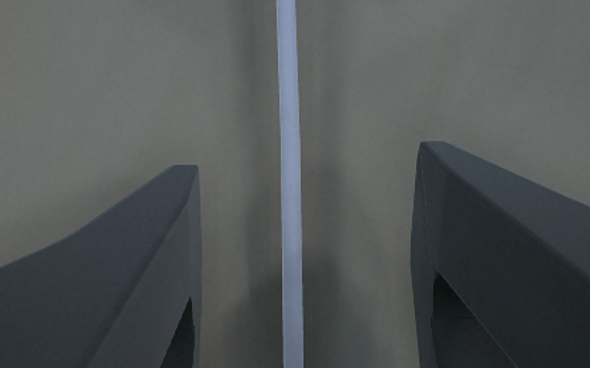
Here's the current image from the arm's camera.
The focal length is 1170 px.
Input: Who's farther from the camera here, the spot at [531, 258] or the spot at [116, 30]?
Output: spot at [116, 30]
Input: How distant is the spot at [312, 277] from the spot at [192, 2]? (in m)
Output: 0.037
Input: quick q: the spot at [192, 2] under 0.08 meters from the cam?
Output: no
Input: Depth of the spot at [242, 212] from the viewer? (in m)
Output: 0.132
